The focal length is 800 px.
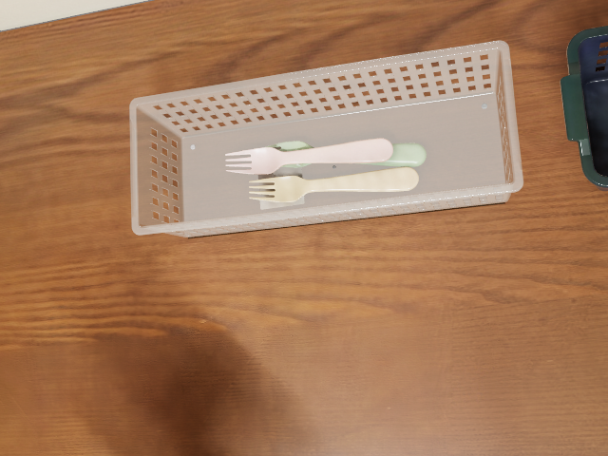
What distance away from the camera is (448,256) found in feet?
2.37

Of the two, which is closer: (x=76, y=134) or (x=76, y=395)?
(x=76, y=395)

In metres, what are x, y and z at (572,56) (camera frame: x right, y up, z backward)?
(0.213, 0.136, -0.636)

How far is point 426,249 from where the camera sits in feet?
2.39

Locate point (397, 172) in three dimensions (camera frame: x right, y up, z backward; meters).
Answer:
(0.086, 0.051, -0.736)

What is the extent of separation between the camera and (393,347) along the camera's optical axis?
721 mm

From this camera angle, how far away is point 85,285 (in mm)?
814

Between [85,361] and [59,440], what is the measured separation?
8.1 centimetres

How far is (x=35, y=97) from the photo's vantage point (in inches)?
34.26

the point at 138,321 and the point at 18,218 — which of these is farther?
the point at 18,218

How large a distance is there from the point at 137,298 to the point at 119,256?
4.8cm

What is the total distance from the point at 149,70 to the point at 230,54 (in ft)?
0.29

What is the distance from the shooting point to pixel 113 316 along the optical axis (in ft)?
2.62

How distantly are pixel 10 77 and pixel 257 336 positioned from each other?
1.336 feet

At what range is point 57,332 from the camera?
2.669ft

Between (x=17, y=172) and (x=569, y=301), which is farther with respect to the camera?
(x=17, y=172)

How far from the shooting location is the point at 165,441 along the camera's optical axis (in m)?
0.76
